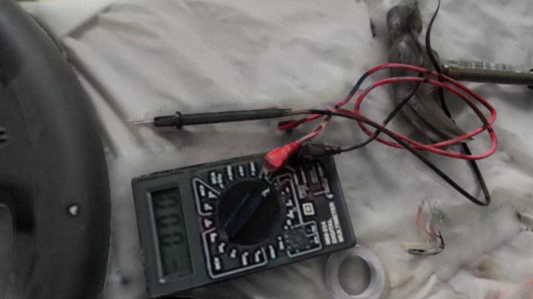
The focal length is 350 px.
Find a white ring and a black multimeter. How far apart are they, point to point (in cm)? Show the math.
White ring: at (331, 275), depth ≈ 21.9 cm
Black multimeter: at (255, 220), depth ≈ 20.7 cm
Difference across the image ≈ 6.1 cm
Depth difference = 21.9 - 20.7 = 1.2 cm
Straight-line distance = √(difference across the image² + depth difference²) = √(6.1² + 1.2²) = 6.2 cm
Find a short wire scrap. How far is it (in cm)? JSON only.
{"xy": [424, 253], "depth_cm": 23.7}
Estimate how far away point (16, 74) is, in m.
0.196
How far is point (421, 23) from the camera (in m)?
0.267
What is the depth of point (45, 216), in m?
0.180
